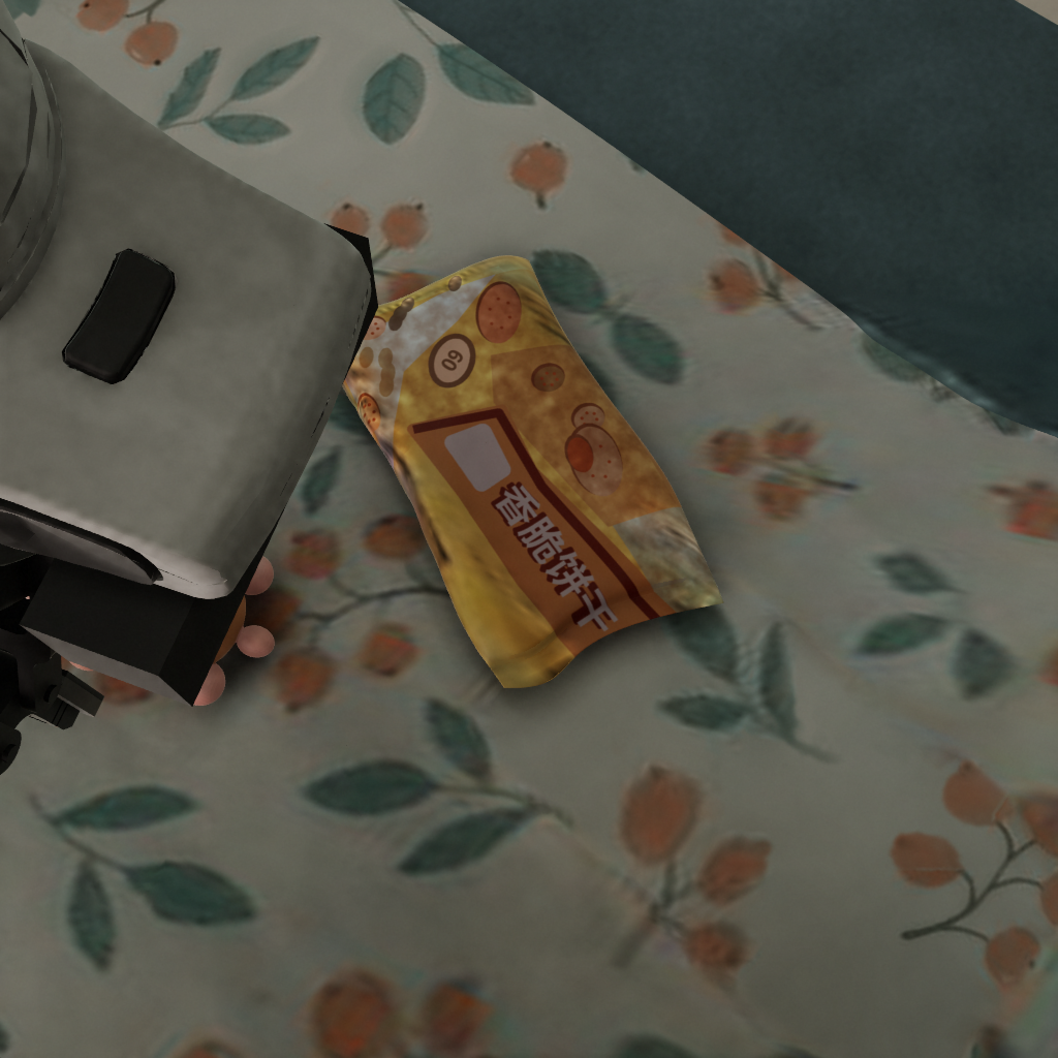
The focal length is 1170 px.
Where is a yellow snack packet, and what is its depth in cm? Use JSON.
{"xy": [541, 446], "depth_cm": 42.8}
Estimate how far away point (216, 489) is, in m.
0.178
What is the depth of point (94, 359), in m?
0.174
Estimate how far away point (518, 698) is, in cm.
41.3
